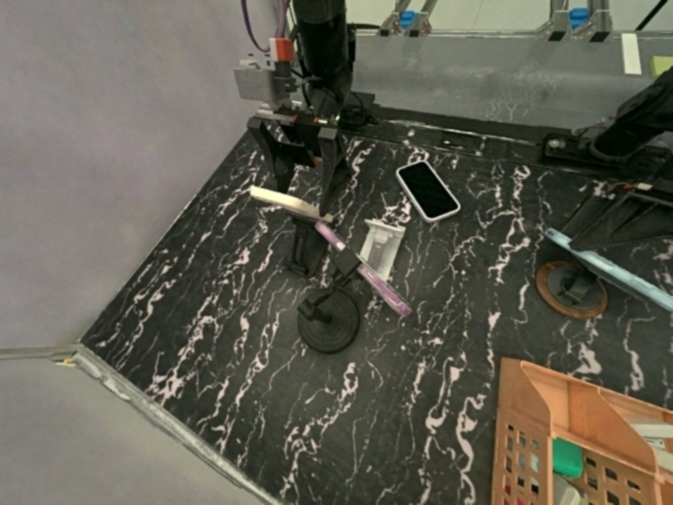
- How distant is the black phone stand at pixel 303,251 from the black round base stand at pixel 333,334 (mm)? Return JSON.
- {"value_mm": 155}
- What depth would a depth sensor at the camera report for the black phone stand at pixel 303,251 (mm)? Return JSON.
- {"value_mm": 368}
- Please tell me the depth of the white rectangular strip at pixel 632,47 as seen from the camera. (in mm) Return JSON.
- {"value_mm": 517}
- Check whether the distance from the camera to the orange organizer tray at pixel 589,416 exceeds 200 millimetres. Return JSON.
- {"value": true}
